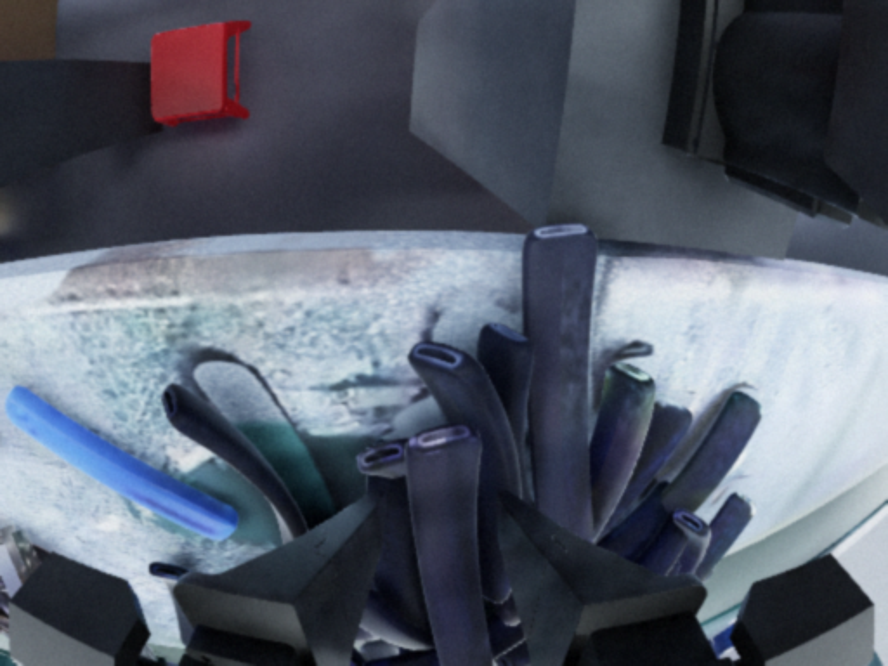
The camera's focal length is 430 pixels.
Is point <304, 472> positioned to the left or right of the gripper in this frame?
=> left
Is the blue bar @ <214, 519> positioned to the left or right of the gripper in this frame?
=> left
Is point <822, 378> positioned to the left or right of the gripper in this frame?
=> right
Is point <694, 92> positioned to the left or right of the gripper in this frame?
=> right
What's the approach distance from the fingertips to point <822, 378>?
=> approx. 9.7 centimeters
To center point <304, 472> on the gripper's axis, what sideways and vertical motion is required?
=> left by 6.0 centimeters, down by 1.5 centimeters
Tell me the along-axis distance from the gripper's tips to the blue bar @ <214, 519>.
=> approx. 1.9 centimeters
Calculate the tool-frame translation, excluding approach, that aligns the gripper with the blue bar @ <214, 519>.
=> left by 10.5 centimeters, down by 3.7 centimeters
